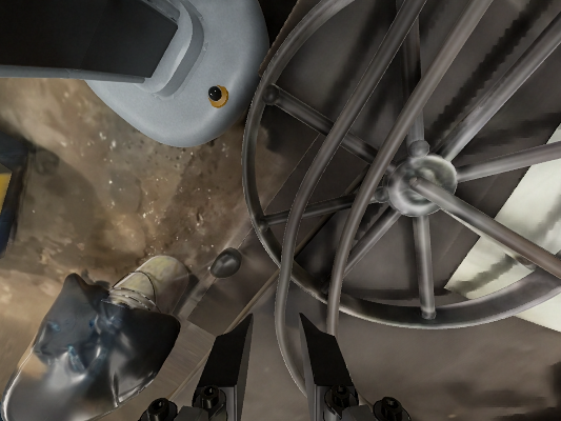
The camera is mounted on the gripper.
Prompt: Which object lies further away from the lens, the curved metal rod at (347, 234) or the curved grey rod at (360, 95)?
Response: The curved metal rod.

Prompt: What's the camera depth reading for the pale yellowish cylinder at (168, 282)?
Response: Approximately 1130 millimetres.

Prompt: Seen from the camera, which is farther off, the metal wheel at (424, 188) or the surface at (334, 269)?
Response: The surface at (334, 269).

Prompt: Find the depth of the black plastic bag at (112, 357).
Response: Approximately 805 millimetres.

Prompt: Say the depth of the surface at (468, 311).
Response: Approximately 126 millimetres.

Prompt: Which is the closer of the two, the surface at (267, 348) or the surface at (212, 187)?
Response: The surface at (267, 348).

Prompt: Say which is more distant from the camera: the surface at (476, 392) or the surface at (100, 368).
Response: The surface at (100, 368).

